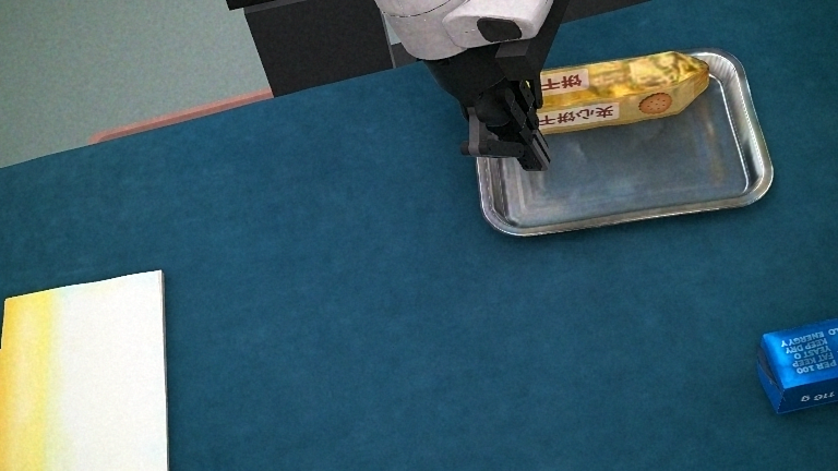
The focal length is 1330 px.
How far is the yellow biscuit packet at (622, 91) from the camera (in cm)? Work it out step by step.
Actual size ≈ 5.8 cm
Opposite edges: (618, 61), (627, 123)
Size in pixels = sqrt((627 - 618)^2 + (123 - 61)^2) = 63 px
Depth = focal length * actual size / size in pixels = 1330 * 5.8 / 63 = 122.4 cm
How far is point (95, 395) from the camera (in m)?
1.141
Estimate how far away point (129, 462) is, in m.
1.100
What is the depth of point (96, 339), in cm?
117.4
